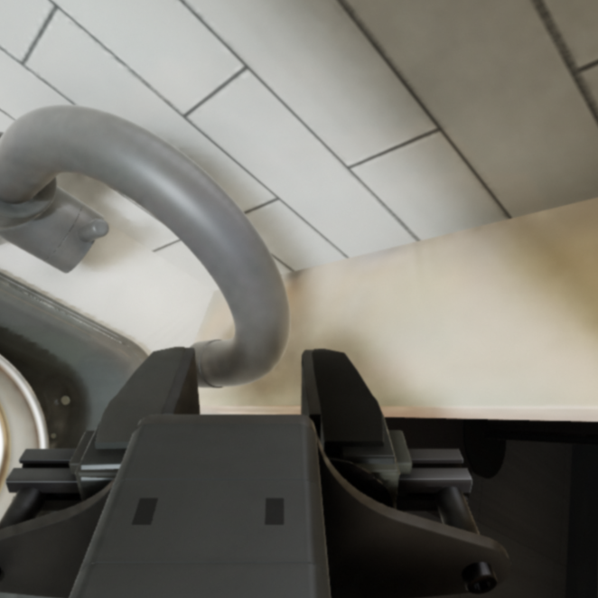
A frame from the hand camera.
(1) How far is the tap spout at pixel (135,155) from where the picture was taken?
Solution: approx. 5.5 inches
(2) Estimate depth: the gray cylinder at pixel (85,233).
Solution: approx. 8.2 inches
(3) What's the range from the camera to the spot at (421,2)?
Solution: approx. 4.9 inches
(4) How far away from the viewer does the spot at (434,439) sit?
Solution: approx. 55.4 inches
(5) Is the spot at (256,199) nearer to the point the photo was taken from than the spot at (413,98)? True or false?
Solution: false
(6) Is the spot at (557,246) nearer the camera than the spot at (0,539), or is it the reverse?
Solution: the spot at (0,539)
